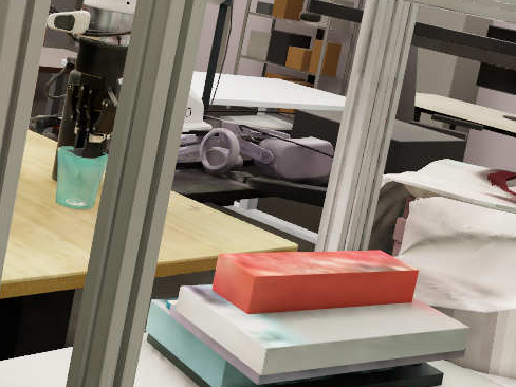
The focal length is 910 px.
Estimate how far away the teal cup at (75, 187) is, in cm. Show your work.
Real size ≈ 8.0 cm
Edge pixels: (72, 208), (82, 157)
Apparent size = sqrt((82 - 72)^2 + (208 - 157)^2) = 52 px
Distance from the camera = focal length * real size / apparent size = 910 * 8.0 / 52 = 140.0 cm
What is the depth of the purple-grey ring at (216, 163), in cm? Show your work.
Real size ≈ 9.3 cm
Edge pixels: (214, 129), (224, 172)
Apparent size = sqrt((224 - 214)^2 + (172 - 129)^2) = 44 px
Distance from the camera = focal length * real size / apparent size = 910 * 9.3 / 44 = 192.3 cm
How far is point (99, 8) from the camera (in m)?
1.324
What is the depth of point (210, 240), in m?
1.345
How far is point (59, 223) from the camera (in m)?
1.278
